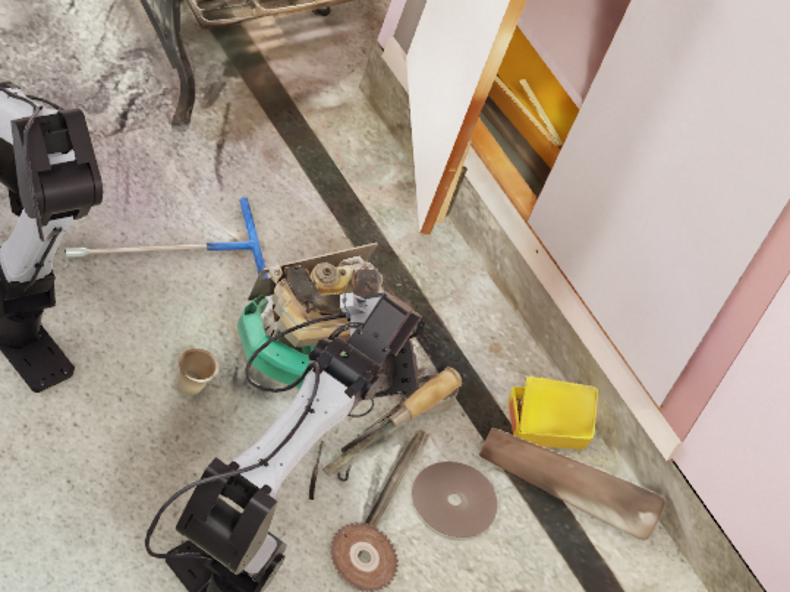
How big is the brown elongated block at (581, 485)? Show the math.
True size ≈ 26.8 cm
Edge pixels: (485, 440), (657, 521)
Apparent size = √((657 - 485)² + (521 - 440)²) = 190 px
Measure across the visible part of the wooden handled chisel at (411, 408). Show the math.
True size ≈ 24.6 cm
Edge pixels: (325, 473), (458, 373)
Apparent size = √((458 - 325)² + (473 - 373)²) = 166 px
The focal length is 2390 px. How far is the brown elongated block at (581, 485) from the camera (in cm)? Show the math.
Distance = focal length × true size / apparent size = 2390 × 26.8 / 190 = 337.1 cm
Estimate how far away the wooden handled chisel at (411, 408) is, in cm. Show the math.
Distance = focal length × true size / apparent size = 2390 × 24.6 / 166 = 354.2 cm
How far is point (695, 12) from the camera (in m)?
3.015
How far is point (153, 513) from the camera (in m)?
3.236
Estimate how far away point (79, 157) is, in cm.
302.5
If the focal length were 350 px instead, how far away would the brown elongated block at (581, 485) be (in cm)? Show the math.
Distance = focal length × true size / apparent size = 350 × 26.8 / 190 = 49.4 cm
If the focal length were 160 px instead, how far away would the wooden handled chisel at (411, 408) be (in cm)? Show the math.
Distance = focal length × true size / apparent size = 160 × 24.6 / 166 = 23.7 cm
